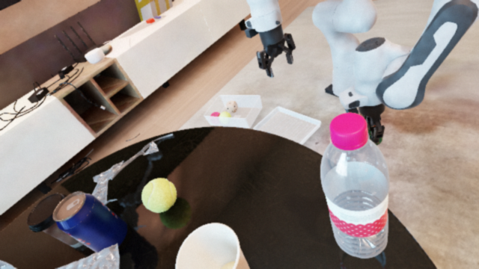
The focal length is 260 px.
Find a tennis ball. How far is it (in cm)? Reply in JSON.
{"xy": [163, 189], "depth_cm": 47.0}
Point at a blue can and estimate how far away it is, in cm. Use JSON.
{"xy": [108, 232], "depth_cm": 44.8}
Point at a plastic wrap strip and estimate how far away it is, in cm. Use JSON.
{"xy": [102, 194], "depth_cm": 50.9}
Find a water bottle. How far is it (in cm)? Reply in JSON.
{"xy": [355, 221], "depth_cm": 27.3}
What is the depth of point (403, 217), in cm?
75.0
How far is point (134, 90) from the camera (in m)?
1.593
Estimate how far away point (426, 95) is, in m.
1.044
